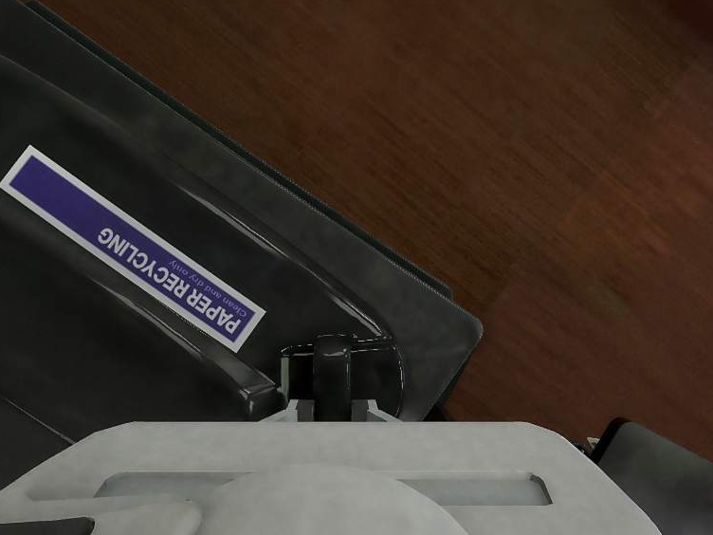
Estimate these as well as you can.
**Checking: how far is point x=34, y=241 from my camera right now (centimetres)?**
around 17.9 centimetres

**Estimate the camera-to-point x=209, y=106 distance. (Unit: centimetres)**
around 122.1 centimetres

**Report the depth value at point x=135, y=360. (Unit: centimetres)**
around 17.5 centimetres

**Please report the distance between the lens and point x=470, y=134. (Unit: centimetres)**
around 127.3 centimetres

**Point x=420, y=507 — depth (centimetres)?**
around 6.1 centimetres

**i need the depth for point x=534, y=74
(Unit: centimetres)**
around 129.2 centimetres

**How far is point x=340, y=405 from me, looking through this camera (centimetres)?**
around 18.1 centimetres

